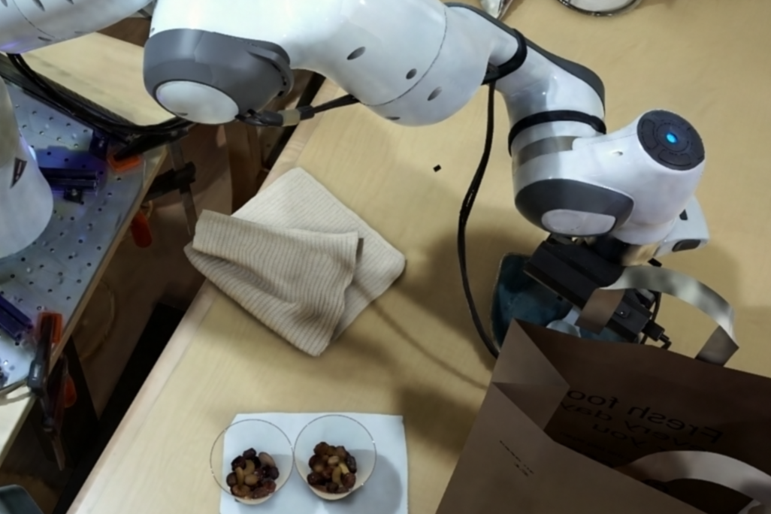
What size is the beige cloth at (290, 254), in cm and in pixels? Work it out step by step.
Actual size ≈ 20.9 cm
Edge pixels: (239, 209), (359, 313)
Apparent size = √((359 - 239)² + (313 - 209)²) = 159 px
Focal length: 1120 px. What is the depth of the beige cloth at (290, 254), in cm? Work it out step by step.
Depth = focal length · actual size / apparent size = 1120 · 20.9 / 159 = 147.2 cm
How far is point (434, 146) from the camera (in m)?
1.516
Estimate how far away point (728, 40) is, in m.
1.657
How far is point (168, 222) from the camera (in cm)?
232.3
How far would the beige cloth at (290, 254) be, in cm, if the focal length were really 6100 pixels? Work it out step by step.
Depth = focal length · actual size / apparent size = 6100 · 20.9 / 159 = 801.8 cm
